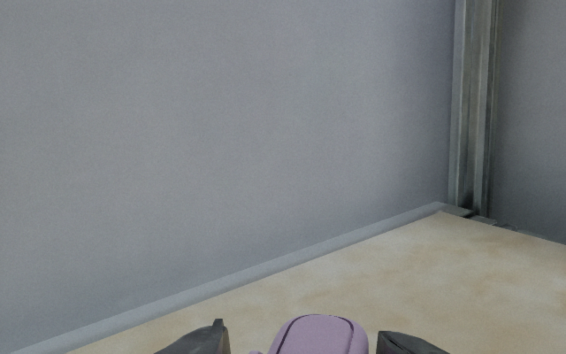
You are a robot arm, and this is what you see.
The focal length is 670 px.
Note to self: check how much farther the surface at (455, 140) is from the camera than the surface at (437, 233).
8.7 cm

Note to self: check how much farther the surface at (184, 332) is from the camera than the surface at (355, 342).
27.6 cm

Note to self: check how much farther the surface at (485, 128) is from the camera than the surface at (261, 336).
23.1 cm

